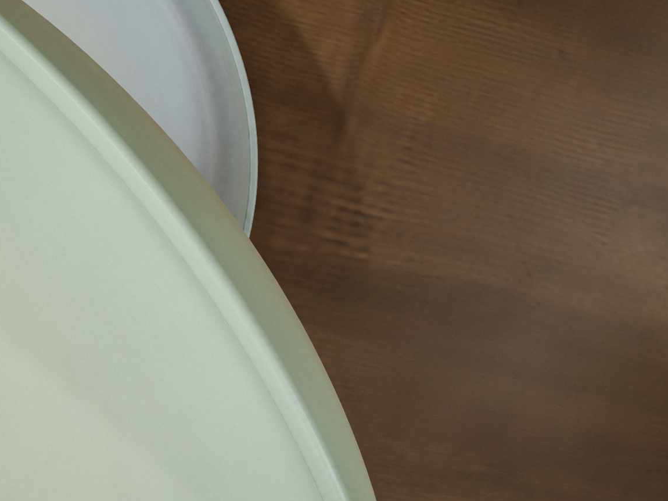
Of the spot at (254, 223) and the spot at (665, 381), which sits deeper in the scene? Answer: spot at (665, 381)
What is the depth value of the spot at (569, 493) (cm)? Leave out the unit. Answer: 33.8
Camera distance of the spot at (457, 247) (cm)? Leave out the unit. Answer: 30.6
